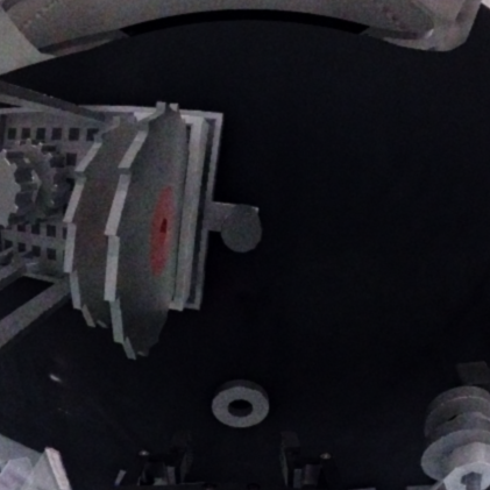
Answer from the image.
Question: What's the forward offset of the clear test tube rack at (43, 489) from the fingertips along the tool axis in inches? Digits only.
Answer: 2.2

Question: What's the forward offset of point (360, 213) from the fingertips along the tool axis in inches? Digits only.
Answer: 0.2

Question: What's the forward offset of point (194, 313) from the fingertips along the tool axis in inches? Digits only.
Answer: 1.0

Question: What's the forward offset of point (409, 325) from the fingertips along the tool axis in inches? Digits only.
Answer: 1.2

Question: You're looking through the wrist camera. How would you move to aim straight at the clear test tube rack at (43, 489) in inches? Digits only. Count right and down as positive.
Answer: [-7.0, 4.3]

Question: If I wanted my jaws lined up with point (409, 325), how far would I slide sideways in inches? Digits only. Positive means right.
Answer: 4.3

